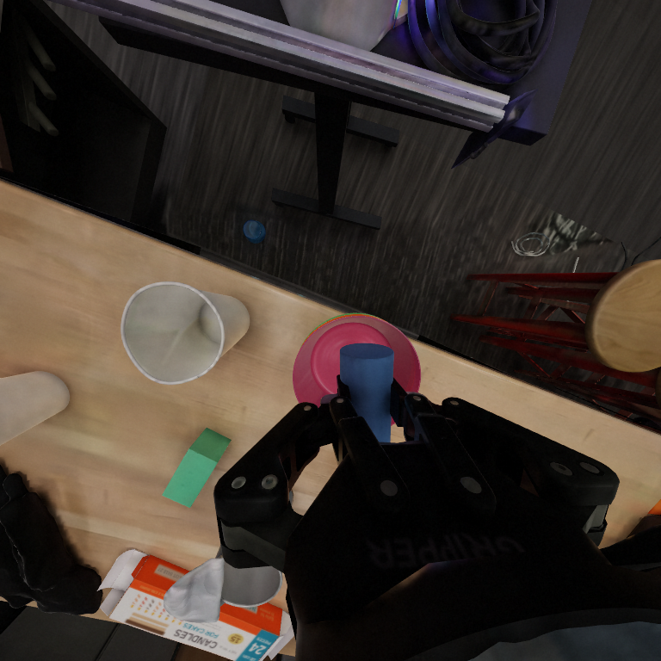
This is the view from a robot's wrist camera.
[INFO] tool-frame move to the empty white cup at [158, 334]: 18.0 cm left, 3.4 cm up, 3.7 cm forward
[INFO] fingertip distance (the green block at [194, 478]): 24.2 cm
